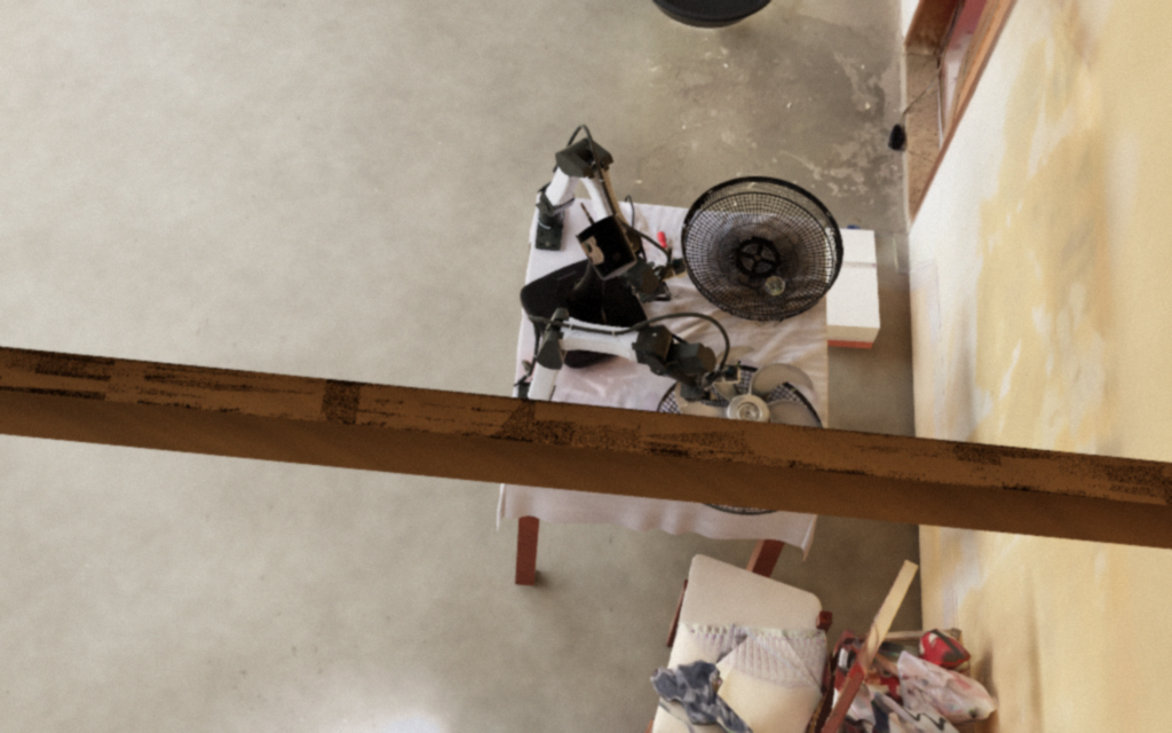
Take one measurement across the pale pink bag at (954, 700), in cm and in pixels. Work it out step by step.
Real size ≈ 22.7 cm
Opposite edges: (898, 676), (988, 714)
Size in the image = √((988 - 898)² + (714 - 676)²) = 98 px
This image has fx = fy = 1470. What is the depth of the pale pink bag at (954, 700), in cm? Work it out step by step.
Distance from the camera = focal length · real size / size in the image = 1470 · 22.7 / 98 = 340.5 cm
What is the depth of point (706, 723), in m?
3.646
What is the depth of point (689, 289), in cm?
391.4
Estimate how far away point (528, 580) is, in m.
4.280
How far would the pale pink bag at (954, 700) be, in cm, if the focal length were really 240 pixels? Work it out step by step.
Distance from the camera = focal length · real size / size in the image = 240 · 22.7 / 98 = 55.6 cm
